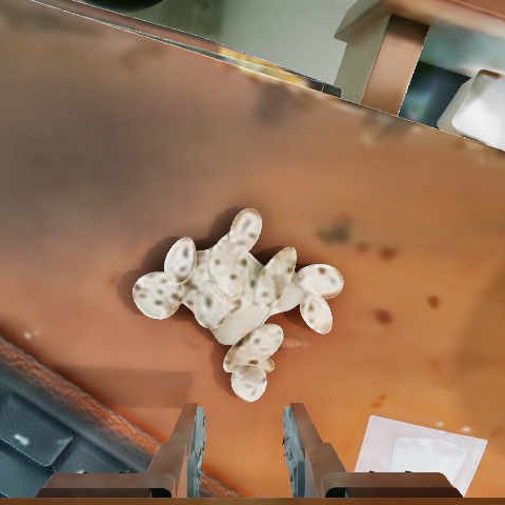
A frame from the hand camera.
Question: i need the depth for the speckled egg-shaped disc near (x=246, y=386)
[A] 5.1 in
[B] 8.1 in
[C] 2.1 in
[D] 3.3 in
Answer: [B]

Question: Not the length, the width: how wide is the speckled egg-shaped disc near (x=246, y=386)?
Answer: 0.5 in

